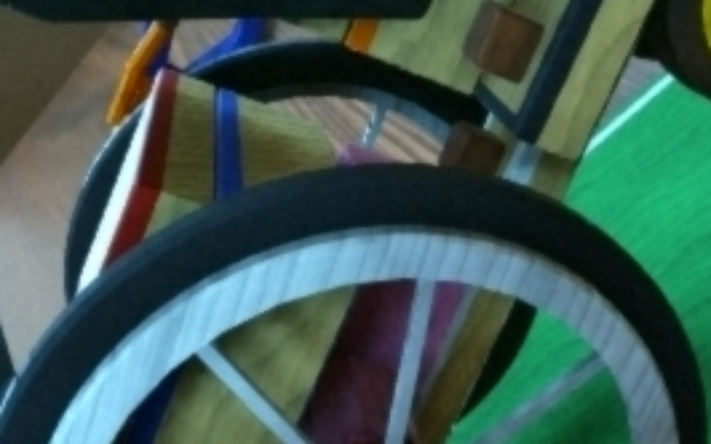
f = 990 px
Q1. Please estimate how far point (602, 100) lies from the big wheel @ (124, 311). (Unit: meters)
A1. 0.098 m.

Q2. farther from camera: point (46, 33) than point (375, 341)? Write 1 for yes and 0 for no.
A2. 1

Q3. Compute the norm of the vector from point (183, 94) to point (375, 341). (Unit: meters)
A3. 0.079 m.

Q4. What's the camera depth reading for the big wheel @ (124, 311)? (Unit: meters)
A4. 0.178 m.

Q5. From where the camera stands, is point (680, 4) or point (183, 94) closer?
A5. Point (680, 4).

